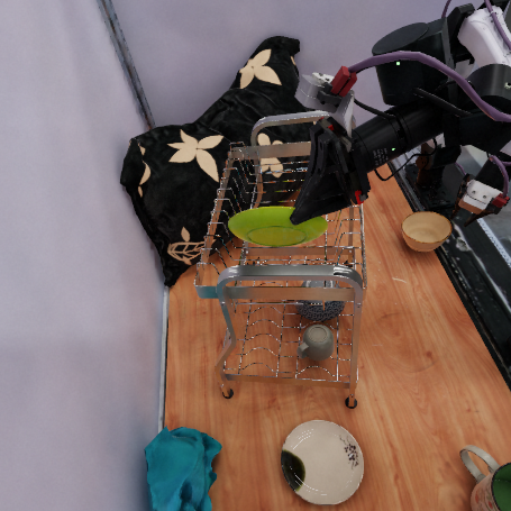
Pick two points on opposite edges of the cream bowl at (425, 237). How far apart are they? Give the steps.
Real size ≈ 11.6 cm
Opposite edges: (406, 242), (444, 216)
Size in the image = √((444 − 406)² + (242 − 216)²) = 46 px
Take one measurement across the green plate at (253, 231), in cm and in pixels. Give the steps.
Real size ≈ 14.8 cm
Opposite edges: (228, 226), (327, 226)
Size in the image = 327 − 228 = 99 px
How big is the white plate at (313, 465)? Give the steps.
Real size ≈ 15.1 cm
Opposite edges: (322, 420), (322, 505)
Size in the image = 505 − 420 = 85 px
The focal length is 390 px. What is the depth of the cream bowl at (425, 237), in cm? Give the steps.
Distance = focal length × real size ÷ size in the image = 390 × 11.6 ÷ 46 = 98.3 cm
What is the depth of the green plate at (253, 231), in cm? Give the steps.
Distance = focal length × real size ÷ size in the image = 390 × 14.8 ÷ 99 = 58.3 cm
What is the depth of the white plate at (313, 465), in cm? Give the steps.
Distance = focal length × real size ÷ size in the image = 390 × 15.1 ÷ 85 = 69.3 cm
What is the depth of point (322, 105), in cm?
43.6
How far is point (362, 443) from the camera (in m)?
0.760
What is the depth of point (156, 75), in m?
1.143
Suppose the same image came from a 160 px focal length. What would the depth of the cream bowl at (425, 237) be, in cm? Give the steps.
Distance = focal length × real size ÷ size in the image = 160 × 11.6 ÷ 46 = 40.3 cm
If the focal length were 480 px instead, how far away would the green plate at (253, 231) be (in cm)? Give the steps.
Distance = focal length × real size ÷ size in the image = 480 × 14.8 ÷ 99 = 71.8 cm
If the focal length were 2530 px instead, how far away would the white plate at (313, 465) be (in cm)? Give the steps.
Distance = focal length × real size ÷ size in the image = 2530 × 15.1 ÷ 85 = 449.4 cm
